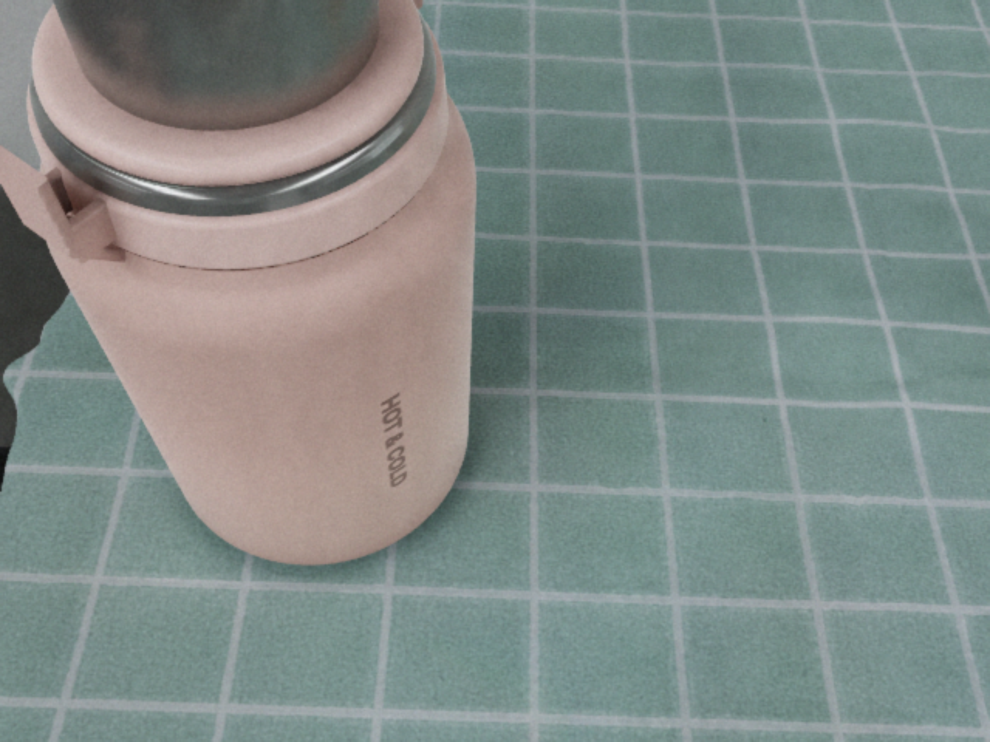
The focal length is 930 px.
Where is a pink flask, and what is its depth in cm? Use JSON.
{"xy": [246, 262], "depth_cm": 19.0}
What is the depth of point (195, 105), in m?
0.174
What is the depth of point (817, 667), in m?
0.303
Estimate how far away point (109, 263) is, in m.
0.199
